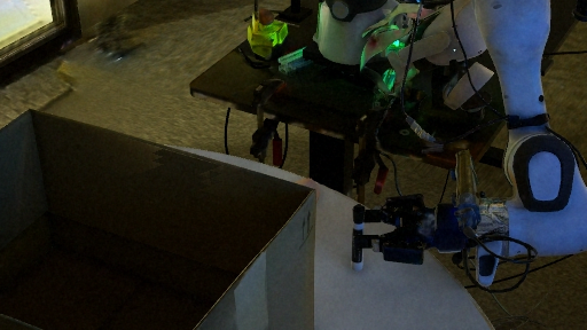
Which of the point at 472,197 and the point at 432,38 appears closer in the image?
the point at 472,197

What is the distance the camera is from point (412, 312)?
1.407 meters

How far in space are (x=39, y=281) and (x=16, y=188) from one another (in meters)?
0.157

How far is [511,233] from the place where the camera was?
1.372 metres

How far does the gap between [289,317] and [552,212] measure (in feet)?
1.359

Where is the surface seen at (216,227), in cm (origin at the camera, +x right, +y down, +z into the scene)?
(-10.7, 8.6, 132.3)

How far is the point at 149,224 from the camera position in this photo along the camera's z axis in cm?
138.1

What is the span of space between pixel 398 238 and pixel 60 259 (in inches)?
20.75

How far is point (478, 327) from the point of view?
137.9 centimetres

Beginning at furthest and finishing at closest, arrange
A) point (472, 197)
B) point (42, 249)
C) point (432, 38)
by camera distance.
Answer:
point (432, 38), point (42, 249), point (472, 197)

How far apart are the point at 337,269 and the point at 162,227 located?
0.290m

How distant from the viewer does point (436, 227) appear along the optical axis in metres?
1.408

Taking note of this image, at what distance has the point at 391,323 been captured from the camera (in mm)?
1387

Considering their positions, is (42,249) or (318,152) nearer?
(42,249)

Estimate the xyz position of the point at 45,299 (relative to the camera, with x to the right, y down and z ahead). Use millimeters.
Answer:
(-367, 199, 1420)

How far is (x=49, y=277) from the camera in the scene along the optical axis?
146.1 centimetres

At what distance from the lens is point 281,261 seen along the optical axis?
1170mm

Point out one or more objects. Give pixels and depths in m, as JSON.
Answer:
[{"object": "yellow-green block", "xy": [268, 34], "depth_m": 1.976}]
